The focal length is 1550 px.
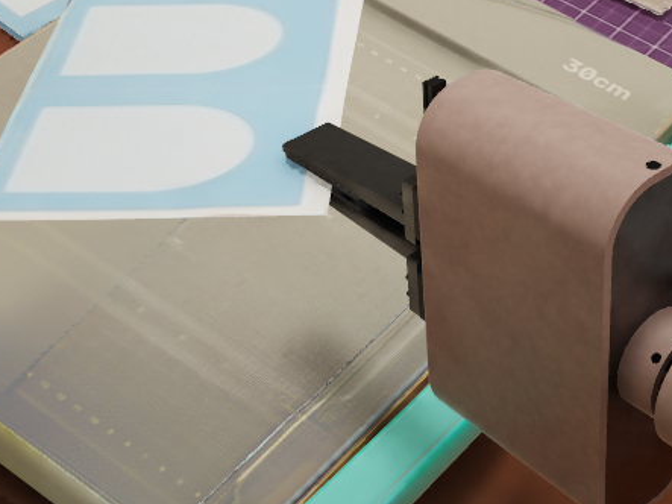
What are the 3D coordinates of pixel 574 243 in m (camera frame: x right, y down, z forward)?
(0.077, -0.003, 0.500)

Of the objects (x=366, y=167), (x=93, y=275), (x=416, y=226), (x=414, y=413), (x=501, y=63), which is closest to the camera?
(x=416, y=226)

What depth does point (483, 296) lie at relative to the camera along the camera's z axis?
557 mm

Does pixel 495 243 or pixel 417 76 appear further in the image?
pixel 417 76

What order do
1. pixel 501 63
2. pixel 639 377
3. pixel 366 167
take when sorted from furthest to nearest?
pixel 501 63 > pixel 366 167 > pixel 639 377

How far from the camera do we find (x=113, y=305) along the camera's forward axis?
0.728m

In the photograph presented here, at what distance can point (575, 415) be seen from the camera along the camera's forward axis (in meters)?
0.540

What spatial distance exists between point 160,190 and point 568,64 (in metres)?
0.302

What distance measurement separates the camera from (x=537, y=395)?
1.821ft

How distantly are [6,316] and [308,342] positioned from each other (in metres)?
0.139

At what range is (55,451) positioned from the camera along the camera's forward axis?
670mm

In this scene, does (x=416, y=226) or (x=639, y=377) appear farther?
(x=416, y=226)

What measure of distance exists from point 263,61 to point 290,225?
87 millimetres

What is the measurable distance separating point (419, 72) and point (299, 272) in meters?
0.166

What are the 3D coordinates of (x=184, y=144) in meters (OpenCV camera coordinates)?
(-0.066, -0.046, 0.674)

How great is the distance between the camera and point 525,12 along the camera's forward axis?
0.886 metres

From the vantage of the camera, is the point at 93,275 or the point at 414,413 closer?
the point at 414,413

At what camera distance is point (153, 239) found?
758 mm

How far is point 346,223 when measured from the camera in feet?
2.538

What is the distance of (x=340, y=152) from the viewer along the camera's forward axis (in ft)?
2.100

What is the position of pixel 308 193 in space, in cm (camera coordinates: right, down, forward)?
(-1.1, -2.4, 63.4)

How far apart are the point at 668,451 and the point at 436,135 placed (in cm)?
14.7

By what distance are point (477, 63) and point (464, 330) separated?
1.042ft
